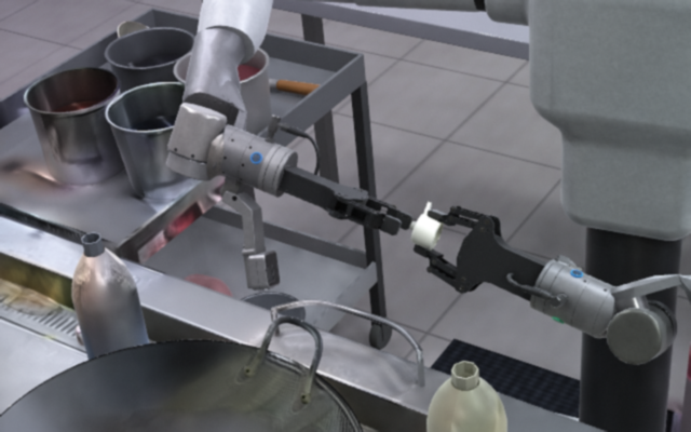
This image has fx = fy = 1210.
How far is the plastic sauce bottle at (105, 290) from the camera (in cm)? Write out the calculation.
True size ~ 8.7 cm
Opposite edges: (72, 300), (135, 283)
Size in the image = sqrt((135 - 72)**2 + (300 - 283)**2) = 65 px
Depth = focal length * true size / size in the image = 1210 * 8.7 / 65 = 162.0 cm
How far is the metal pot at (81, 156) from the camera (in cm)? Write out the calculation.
True size ~ 22.7 cm
Opposite edges: (71, 68), (77, 184)
Size in the image = sqrt((77 - 71)**2 + (184 - 68)**2) = 116 px
Depth = focal length * true size / size in the image = 1210 * 22.7 / 116 = 236.8 cm
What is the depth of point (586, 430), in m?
1.519
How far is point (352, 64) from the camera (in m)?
2.421
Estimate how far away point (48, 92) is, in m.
2.258
